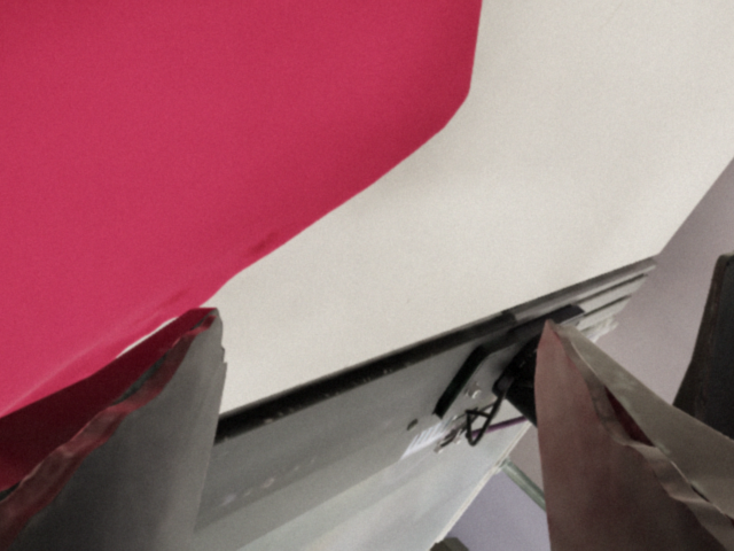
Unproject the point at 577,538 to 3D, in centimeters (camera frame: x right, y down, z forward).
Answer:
(2.8, 3.5, 11.9)

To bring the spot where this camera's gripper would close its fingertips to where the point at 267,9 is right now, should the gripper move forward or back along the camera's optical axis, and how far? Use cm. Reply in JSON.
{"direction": "forward", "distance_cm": 6.8}

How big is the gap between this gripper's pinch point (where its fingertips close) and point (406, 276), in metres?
0.307

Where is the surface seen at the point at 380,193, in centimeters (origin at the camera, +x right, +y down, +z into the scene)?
(0.5, -3.4, 36.7)

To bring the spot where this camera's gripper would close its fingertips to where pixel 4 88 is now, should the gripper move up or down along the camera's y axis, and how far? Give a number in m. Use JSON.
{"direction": "up", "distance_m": 0.040}

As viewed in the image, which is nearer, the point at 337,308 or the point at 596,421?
the point at 596,421

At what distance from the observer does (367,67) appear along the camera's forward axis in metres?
0.257

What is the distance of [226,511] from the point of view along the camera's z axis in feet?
1.606

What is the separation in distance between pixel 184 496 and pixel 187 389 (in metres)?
0.016

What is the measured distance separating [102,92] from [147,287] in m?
0.073

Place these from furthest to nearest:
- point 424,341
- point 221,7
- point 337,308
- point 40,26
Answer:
point 424,341 → point 337,308 → point 221,7 → point 40,26

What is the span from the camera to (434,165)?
38.7 cm

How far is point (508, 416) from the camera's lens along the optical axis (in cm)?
91.7

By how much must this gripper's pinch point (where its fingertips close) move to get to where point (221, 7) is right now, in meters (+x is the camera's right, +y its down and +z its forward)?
(-0.035, -0.063, 0.056)

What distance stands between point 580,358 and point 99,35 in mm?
115

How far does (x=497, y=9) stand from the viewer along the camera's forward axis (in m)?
0.335

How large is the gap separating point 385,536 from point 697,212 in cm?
46.4

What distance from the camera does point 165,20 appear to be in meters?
0.189

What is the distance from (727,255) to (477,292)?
0.786ft

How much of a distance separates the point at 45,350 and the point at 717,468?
0.614 ft

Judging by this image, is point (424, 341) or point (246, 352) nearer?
point (246, 352)

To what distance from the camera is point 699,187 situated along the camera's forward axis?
0.830 meters

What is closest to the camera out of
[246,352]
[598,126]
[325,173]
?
[325,173]

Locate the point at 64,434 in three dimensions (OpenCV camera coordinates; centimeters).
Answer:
(-3.0, 1.6, 9.1)

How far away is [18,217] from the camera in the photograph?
19.5 centimetres

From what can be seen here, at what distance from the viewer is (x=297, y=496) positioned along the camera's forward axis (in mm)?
564

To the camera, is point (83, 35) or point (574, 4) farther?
point (574, 4)
